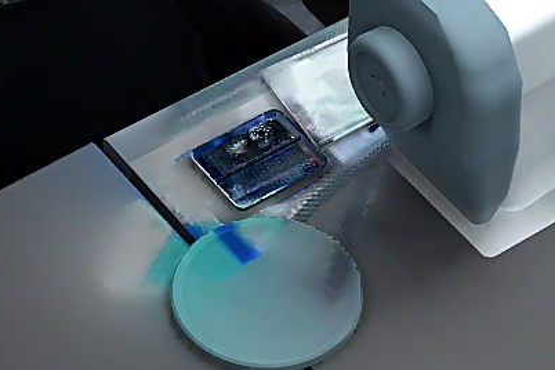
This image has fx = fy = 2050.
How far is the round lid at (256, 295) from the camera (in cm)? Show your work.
Actual span ≈ 15.1 cm
Opposite edges: (169, 295), (362, 295)
Span in the image = 362 − 169 = 193 px
Distance from the camera = focal length × actual span / span in the image = 2050 × 15.1 / 193 = 160.4 cm
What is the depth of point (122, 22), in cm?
213.8
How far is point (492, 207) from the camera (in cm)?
161.8
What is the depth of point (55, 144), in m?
2.044
